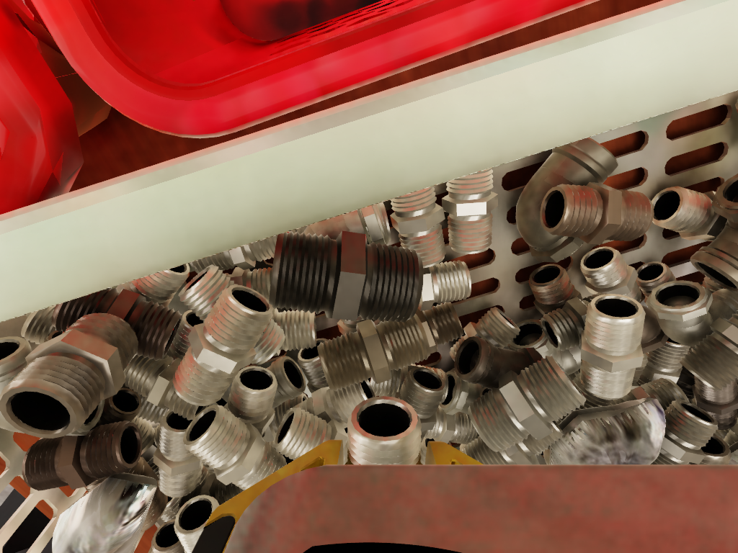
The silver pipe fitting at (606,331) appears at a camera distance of 15.4 centimeters.
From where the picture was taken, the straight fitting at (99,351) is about 12.6 centimeters away.
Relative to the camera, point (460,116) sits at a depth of 6.2 centimeters.
